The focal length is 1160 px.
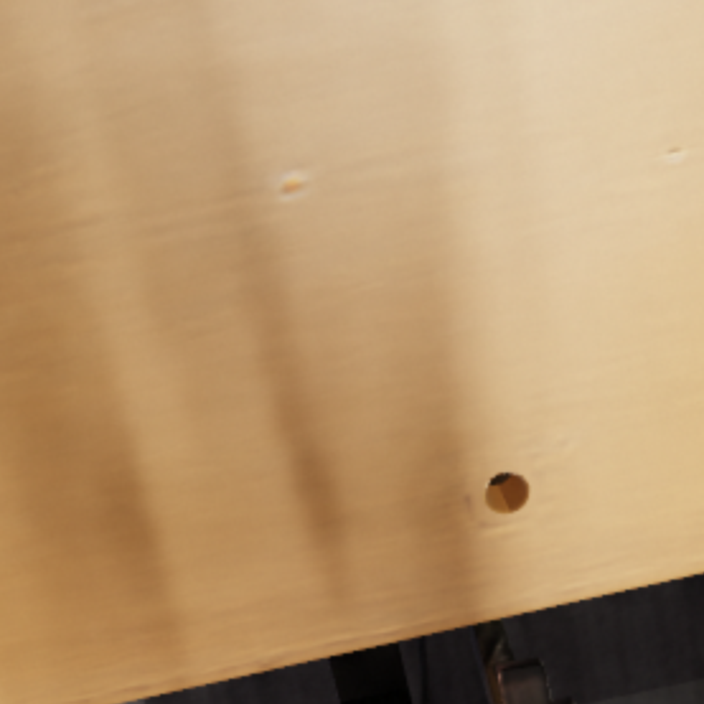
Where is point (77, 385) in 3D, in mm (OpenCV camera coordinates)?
(-47, 6, 198)

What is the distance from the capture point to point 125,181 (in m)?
0.188

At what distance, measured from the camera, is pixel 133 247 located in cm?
19.2

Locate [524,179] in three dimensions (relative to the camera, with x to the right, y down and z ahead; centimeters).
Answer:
(2.8, -2.8, 19.4)

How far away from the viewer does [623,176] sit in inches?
7.67

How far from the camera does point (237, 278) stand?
0.638ft

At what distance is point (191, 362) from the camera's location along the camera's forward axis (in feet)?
0.650

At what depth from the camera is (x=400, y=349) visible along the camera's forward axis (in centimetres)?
20.1

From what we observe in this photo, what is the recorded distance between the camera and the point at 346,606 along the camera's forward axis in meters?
0.215

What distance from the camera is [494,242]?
0.644 ft

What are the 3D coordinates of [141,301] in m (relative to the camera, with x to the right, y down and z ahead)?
(-0.036, -0.008, 0.194)

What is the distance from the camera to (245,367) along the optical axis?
0.199m
